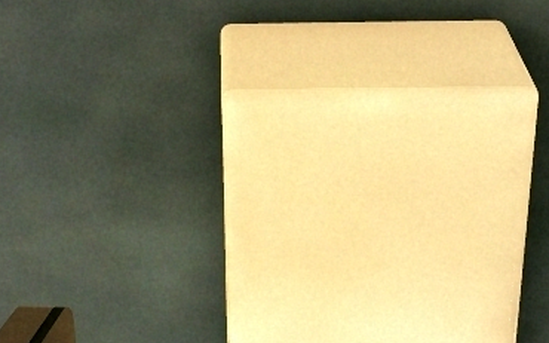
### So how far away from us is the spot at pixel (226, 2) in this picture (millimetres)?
187

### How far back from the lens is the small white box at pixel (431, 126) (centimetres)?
16.8

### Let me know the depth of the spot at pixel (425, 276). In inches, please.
7.2

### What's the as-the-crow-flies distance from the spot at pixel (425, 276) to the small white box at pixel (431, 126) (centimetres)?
2.9

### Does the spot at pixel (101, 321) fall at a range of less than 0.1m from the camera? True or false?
false

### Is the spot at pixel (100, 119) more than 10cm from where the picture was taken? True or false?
true

